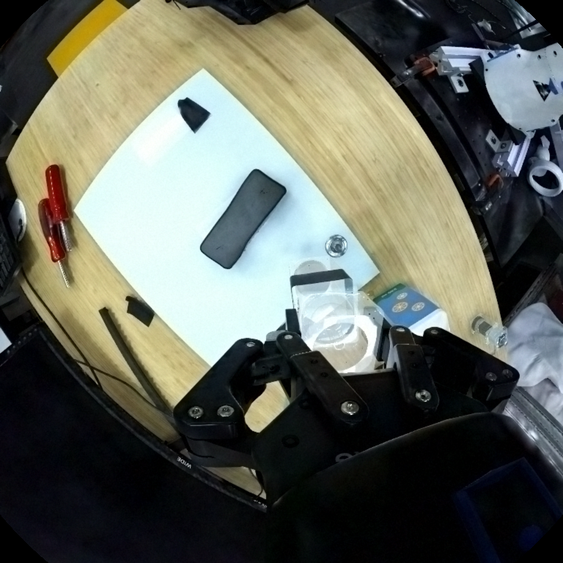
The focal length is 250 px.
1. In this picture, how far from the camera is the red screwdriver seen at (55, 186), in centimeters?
27 cm
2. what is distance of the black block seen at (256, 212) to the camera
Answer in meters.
0.29 m
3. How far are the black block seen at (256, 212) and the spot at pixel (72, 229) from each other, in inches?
13 in
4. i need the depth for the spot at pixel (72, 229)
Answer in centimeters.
31 cm
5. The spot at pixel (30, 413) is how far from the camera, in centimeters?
19 cm
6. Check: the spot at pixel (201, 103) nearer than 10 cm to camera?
no
